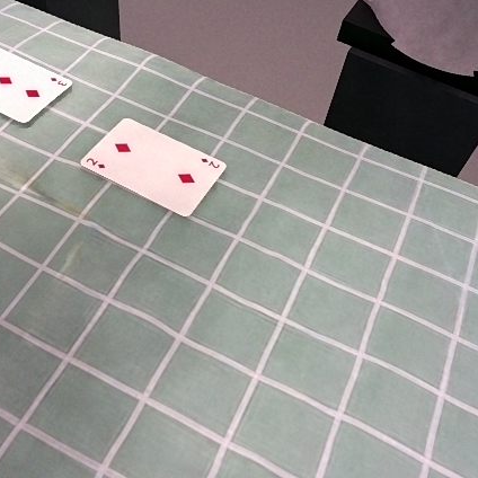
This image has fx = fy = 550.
Operator: what is distance of the playing card located at (175, 168) to the camera
Tell me briefly.
Robot: Approximately 37.8 cm.
Operator: From end to end, how long is the playing card located at (175, 168)? Tell me briefly.
Robot: close to 8.6 cm
